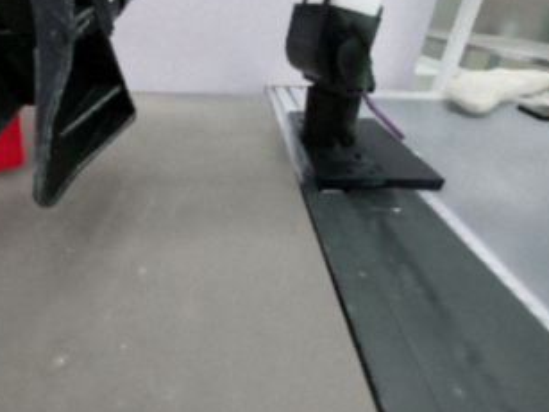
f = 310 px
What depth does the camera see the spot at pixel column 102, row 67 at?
154 mm
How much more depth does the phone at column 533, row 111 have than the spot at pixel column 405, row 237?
306 mm
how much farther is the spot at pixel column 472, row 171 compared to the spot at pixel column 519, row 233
92 mm
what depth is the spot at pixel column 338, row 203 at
305 mm
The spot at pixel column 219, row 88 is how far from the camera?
629 mm
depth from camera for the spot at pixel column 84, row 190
280 mm
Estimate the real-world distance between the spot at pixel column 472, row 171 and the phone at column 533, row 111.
307 mm
